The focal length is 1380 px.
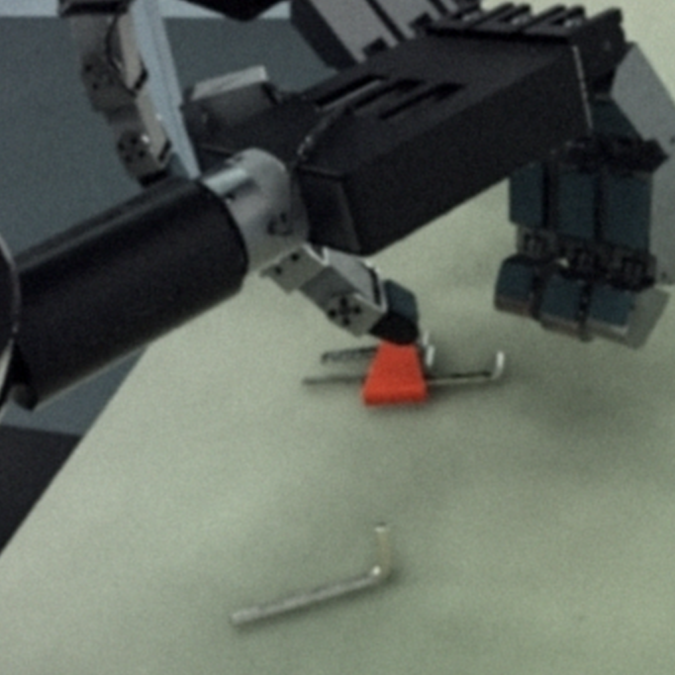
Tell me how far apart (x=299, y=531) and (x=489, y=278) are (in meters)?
0.206

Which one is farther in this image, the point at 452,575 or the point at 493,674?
the point at 452,575

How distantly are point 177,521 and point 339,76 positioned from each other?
0.214 metres

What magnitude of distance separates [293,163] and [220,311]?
274 mm

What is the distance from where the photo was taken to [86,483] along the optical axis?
665 mm

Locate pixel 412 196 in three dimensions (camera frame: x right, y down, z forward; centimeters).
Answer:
(2.7, -5.1, 50.1)

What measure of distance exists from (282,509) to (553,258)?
0.570 ft

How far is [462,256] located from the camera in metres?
0.773

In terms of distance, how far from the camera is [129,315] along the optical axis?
1.547ft

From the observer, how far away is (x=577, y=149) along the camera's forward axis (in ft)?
2.071

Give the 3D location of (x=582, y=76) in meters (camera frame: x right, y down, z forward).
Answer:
(0.097, -0.103, 0.548)

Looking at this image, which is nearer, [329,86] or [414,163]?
[414,163]

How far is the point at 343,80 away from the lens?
0.581m

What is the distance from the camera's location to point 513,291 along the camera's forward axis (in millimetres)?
653

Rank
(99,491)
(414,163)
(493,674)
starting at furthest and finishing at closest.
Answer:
(99,491)
(493,674)
(414,163)

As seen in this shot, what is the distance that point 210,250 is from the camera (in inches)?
19.11

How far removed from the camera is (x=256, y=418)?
685mm
